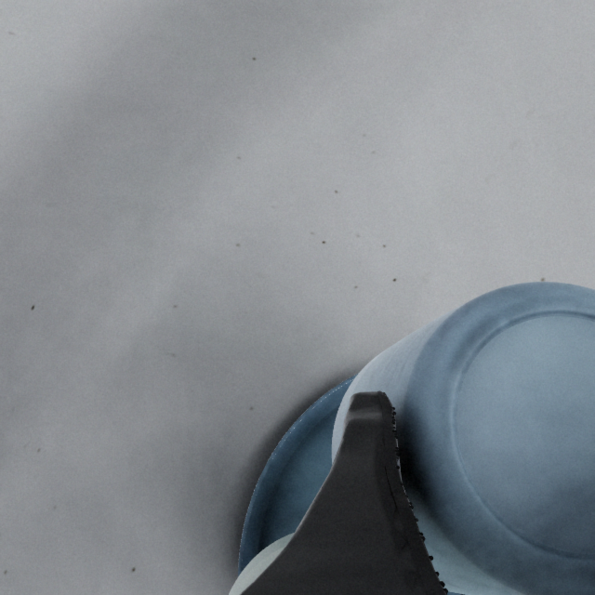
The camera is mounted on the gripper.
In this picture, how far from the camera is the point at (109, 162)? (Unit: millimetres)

314 millimetres

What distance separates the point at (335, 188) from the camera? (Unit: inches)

12.0 inches

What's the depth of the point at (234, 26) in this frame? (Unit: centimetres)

33.6 centimetres

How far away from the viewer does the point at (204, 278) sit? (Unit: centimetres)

29.4 centimetres

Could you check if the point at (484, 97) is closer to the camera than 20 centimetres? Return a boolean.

false

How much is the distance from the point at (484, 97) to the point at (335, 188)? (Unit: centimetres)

9.6 centimetres

